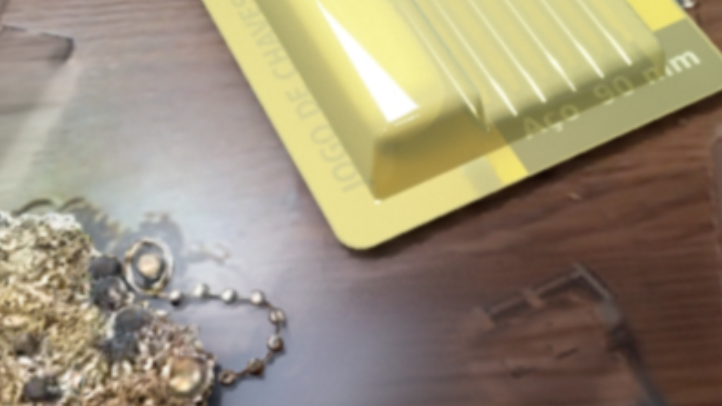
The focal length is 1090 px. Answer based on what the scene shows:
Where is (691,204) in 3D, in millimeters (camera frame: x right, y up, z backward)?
(62, 0, -206)

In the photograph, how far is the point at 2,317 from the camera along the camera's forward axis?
18.6 cm

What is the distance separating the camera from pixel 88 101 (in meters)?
0.222

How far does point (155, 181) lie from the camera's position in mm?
211

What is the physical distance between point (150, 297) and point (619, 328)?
0.277ft

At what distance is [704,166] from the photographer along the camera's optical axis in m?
0.210

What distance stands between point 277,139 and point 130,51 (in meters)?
0.039

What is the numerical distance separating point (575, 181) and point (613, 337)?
0.033 m

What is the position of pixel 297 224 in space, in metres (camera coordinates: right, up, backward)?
(-0.012, -0.004, -0.206)

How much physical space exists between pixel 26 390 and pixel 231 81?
0.255 feet

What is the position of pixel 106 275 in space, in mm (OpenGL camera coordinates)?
(-46, -13, -193)

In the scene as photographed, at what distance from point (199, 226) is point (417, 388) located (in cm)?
5.2

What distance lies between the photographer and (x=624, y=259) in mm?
200

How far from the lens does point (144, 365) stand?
0.182 meters

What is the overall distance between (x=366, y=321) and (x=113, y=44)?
84 millimetres

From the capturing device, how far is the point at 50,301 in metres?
0.188

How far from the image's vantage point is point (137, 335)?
18.6 cm

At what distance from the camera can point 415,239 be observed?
203mm
